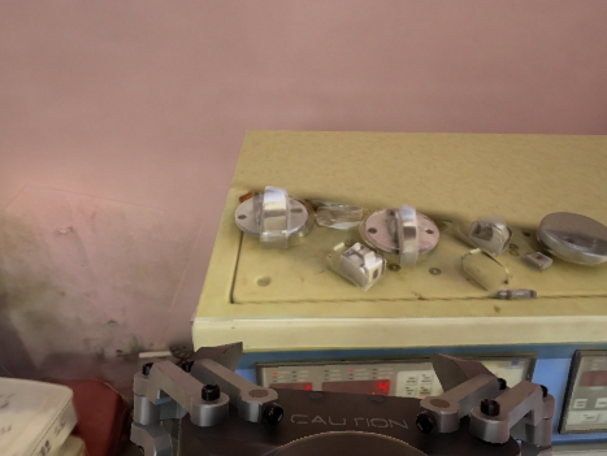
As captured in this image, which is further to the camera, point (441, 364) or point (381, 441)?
point (441, 364)

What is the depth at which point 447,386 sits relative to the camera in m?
0.185

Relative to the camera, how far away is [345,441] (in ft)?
0.273

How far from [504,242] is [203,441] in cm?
38.1

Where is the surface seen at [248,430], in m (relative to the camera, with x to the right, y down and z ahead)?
(-0.014, 0.054, 0.110)

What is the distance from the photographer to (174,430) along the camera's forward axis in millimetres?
150

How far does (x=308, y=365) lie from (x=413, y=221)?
17.9 centimetres

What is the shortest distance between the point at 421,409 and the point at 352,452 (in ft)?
0.140

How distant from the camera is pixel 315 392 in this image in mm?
136

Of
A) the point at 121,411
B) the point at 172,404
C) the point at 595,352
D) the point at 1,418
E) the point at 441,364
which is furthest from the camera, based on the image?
the point at 121,411

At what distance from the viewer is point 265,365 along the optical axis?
1.196 feet

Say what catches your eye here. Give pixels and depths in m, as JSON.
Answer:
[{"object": "metal disc", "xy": [595, 243], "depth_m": 0.391}, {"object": "grey block", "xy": [490, 229], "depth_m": 0.414}]

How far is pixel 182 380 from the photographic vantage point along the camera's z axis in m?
0.127

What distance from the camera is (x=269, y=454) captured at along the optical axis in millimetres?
93

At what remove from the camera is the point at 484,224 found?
421mm

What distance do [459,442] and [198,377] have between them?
8.4 cm

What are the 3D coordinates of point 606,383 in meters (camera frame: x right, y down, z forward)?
(0.294, 0.152, 0.385)

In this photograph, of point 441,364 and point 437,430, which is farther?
point 441,364
